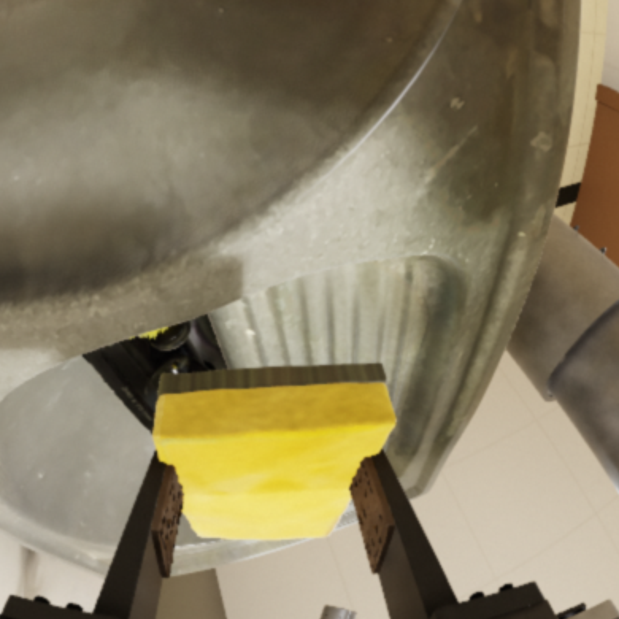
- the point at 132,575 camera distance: 81 millimetres.
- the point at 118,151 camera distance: 263 millimetres.
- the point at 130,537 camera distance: 92 millimetres.
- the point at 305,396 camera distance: 125 millimetres.
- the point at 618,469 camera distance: 295 millimetres.
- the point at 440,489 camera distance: 1696 millimetres.
